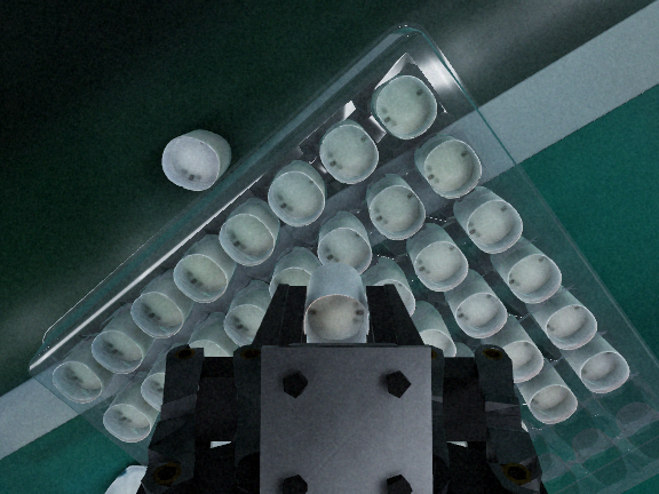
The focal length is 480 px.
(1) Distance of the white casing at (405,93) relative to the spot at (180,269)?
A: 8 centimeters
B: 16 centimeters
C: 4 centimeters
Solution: B
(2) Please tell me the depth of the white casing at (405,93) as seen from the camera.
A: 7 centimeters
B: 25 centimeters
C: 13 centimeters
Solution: B
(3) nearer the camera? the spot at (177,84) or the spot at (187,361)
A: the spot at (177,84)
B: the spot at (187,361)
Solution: B
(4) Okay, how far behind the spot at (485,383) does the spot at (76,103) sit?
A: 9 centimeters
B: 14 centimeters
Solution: B
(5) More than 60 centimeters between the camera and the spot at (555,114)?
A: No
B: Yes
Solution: A
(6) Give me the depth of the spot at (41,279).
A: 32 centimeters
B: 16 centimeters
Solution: A
